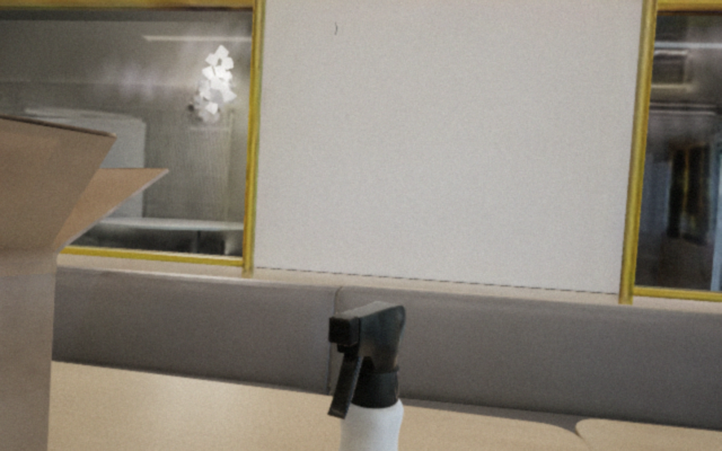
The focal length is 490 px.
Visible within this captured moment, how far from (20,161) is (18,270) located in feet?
0.277

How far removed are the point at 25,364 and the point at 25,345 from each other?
0.012 metres

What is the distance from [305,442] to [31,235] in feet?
1.452

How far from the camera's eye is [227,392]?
76.0 cm

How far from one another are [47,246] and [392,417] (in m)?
0.235

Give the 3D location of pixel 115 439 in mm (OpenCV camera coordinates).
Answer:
(-299, 261, 600)

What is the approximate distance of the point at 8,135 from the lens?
0.233 metres

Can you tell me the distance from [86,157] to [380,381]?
0.679 feet

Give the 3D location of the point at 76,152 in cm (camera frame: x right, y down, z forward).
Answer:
(-15.3, -3.9, 26.3)

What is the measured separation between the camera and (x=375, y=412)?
0.931ft

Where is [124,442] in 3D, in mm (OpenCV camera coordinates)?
(-285, 262, 593)

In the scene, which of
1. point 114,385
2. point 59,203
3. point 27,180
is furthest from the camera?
point 114,385

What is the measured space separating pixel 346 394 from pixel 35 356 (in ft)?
0.663

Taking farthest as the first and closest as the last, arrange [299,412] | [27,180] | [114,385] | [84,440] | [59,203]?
[114,385] → [299,412] → [84,440] → [59,203] → [27,180]

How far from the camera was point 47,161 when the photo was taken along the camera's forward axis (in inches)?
10.13

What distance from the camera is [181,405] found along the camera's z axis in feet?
2.316

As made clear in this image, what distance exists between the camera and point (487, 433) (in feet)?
2.218

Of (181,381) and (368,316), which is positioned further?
(181,381)

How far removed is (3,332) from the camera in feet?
0.959

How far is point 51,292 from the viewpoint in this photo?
0.314 metres

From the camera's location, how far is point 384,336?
0.283 metres

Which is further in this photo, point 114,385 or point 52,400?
point 114,385

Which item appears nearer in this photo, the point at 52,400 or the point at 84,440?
the point at 84,440
